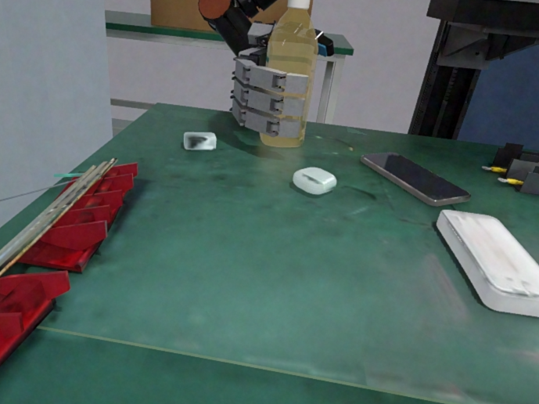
Pick the farther one: the long black bar at (501,166) or the white earbud case at (303,181).
The long black bar

Tell me the distance from the camera to the smartphone at (412,182). In meters, please. Roughly is fine.
0.57 meters

Set the gripper width for the white earbud case at (303,181): how wide is it? In meters, please. Roughly is fine.
0.06 meters

Tell me the distance from the camera to the white power bank at (504,270). In meters, please. Roughly is fine.
0.38 meters

